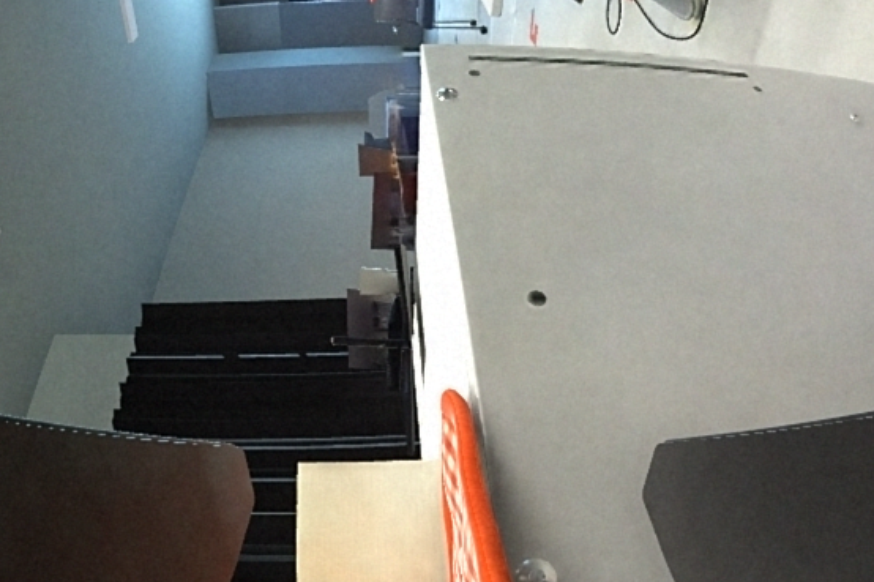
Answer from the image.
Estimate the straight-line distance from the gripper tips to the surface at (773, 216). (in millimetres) 179 millimetres.
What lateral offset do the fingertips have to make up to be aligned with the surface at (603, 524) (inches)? Right 1.5 inches.
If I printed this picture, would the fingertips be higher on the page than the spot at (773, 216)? No.
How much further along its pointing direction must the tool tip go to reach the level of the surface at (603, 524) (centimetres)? 2.5 centimetres.
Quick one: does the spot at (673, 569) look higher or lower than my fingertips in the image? Lower.
